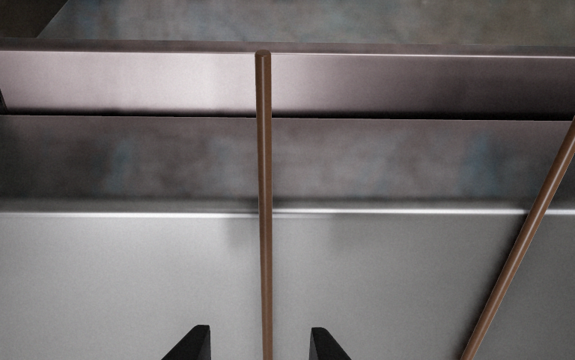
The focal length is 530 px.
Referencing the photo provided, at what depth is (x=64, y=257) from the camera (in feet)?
0.418

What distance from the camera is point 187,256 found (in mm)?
128

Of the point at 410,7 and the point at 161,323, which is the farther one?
the point at 410,7

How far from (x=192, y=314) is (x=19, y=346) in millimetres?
52

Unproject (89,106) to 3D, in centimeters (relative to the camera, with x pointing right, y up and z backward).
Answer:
(-5.9, 2.2, -15.6)

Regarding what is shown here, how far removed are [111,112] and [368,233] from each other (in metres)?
0.086

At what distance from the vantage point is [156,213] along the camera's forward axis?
0.120 metres

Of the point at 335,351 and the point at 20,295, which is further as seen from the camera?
the point at 20,295

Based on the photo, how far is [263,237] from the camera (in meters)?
0.120

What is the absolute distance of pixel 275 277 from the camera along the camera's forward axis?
13.3 centimetres

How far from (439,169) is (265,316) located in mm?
58

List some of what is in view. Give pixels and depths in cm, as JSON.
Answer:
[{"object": "skewer", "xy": [263, 108], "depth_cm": 9.9}]

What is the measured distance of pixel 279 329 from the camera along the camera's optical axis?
14.7cm

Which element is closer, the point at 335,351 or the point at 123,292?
the point at 335,351

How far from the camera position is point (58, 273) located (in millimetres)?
131

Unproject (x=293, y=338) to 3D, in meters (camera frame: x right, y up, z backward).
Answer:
(0.002, -0.045, -0.149)

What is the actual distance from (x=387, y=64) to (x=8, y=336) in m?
0.130

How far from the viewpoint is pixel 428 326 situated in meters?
0.147
